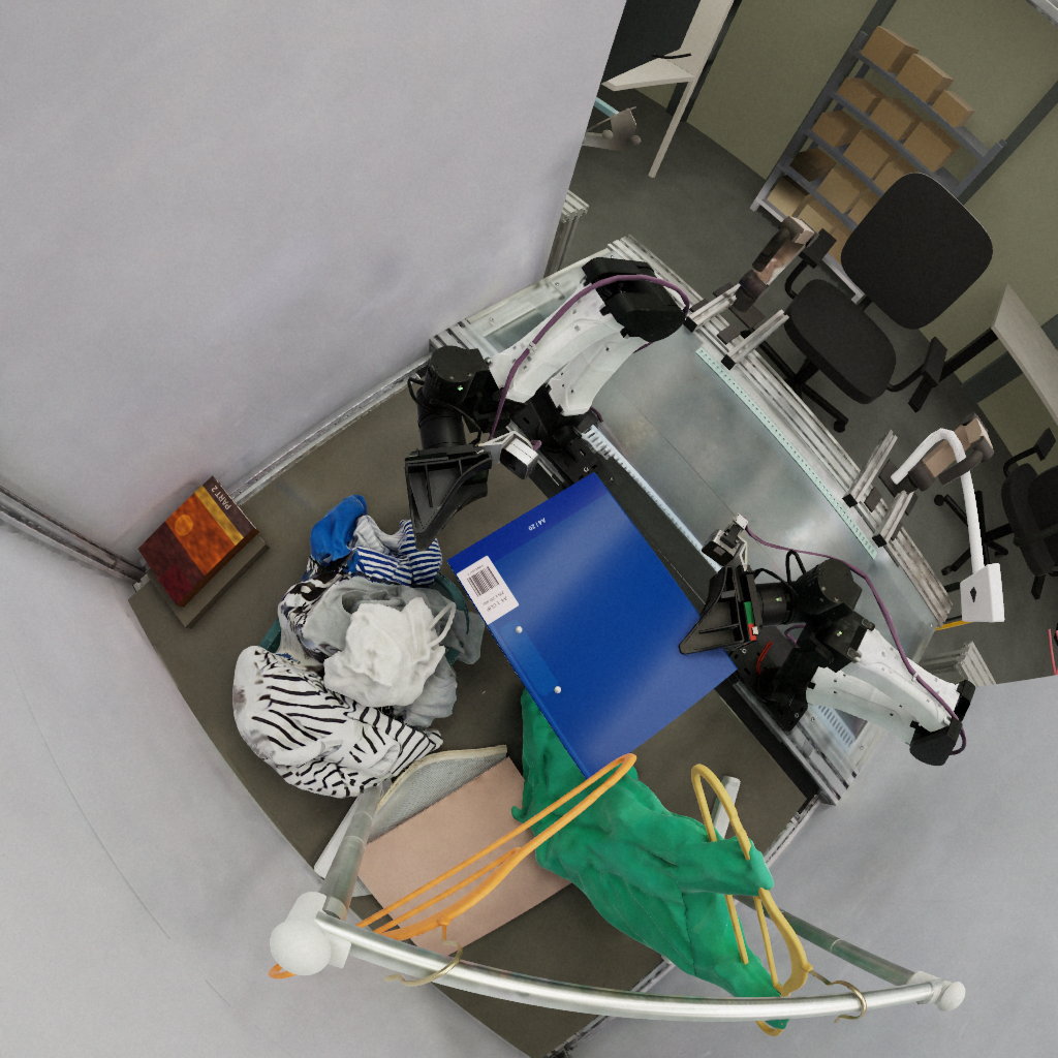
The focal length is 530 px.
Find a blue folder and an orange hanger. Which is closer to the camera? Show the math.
Blue folder: pixel (613, 687), depth ≈ 59.4 cm
Orange hanger: pixel (397, 934), depth ≈ 30.1 cm
Depths: 30.1 < 59.4
Closer: orange hanger
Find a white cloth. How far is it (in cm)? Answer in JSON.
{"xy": [404, 643], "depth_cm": 66.6}
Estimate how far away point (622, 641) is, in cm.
61.7
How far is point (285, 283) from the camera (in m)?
0.611
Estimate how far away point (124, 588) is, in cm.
77.8
